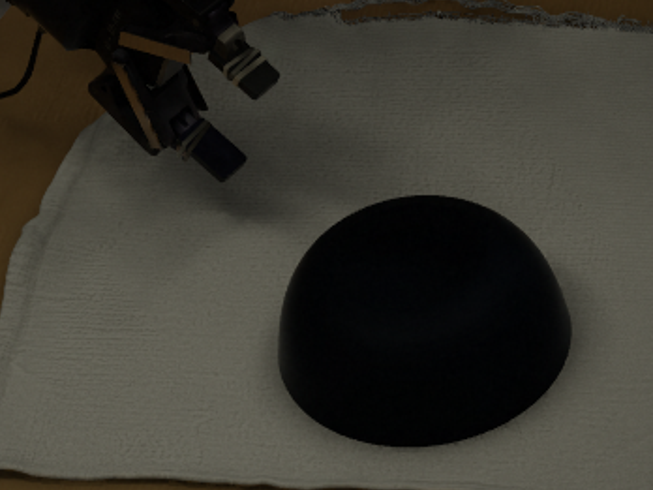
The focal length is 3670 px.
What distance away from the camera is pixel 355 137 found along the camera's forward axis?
7.477 ft

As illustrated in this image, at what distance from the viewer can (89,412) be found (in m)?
2.13

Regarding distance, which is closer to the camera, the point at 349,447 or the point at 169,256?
the point at 349,447

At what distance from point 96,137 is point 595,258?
1.088ft

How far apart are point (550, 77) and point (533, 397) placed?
285 mm

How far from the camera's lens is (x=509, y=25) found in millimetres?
2339

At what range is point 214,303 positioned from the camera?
7.170 ft

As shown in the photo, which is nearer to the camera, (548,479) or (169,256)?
(548,479)

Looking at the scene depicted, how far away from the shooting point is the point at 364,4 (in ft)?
7.79

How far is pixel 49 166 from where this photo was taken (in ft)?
7.55

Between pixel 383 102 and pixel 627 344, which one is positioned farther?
pixel 383 102

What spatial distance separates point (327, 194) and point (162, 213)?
102 millimetres

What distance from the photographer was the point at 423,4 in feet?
7.78

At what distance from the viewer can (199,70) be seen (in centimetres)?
232.0

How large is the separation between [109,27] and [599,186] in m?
0.31

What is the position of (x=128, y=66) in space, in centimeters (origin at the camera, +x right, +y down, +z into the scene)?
(-11.6, -10.4, 214.5)

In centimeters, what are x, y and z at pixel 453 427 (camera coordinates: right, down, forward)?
(7.1, 10.2, 206.7)
